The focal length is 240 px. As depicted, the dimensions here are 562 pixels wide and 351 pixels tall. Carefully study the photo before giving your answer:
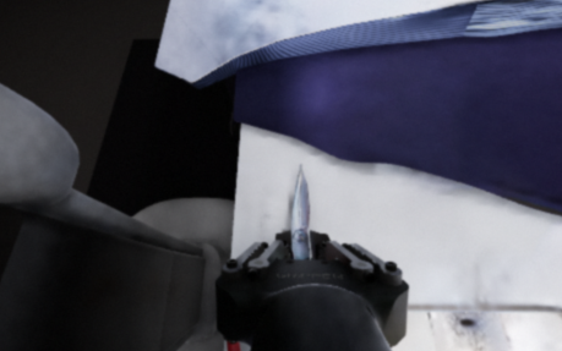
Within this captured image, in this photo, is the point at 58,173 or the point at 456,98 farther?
the point at 456,98

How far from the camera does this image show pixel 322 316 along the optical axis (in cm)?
7.0

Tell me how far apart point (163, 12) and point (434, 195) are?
6.091ft

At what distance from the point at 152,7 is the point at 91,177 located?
1153 millimetres

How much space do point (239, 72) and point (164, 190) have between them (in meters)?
0.90

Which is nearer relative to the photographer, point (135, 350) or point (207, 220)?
point (135, 350)

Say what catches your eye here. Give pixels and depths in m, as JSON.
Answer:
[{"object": "dark navy fabric", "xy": [485, 115], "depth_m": 0.277}, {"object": "scissors", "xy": [301, 213], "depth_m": 0.232}]

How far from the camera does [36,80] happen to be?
134.1cm

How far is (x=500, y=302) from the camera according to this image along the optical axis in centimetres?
22.2

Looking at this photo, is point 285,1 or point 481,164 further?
point 285,1

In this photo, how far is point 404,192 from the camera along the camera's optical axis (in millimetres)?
265

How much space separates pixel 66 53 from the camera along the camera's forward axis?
141.1cm

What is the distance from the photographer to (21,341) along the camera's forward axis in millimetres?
121

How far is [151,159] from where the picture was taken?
44.46 inches

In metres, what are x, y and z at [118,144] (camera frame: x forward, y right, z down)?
(1.165, -0.792, -0.147)

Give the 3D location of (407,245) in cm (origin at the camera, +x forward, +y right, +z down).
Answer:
(24.4, 13.2, 7.3)

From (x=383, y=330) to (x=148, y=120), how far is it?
1.37 metres

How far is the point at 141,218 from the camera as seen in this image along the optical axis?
0.76 m
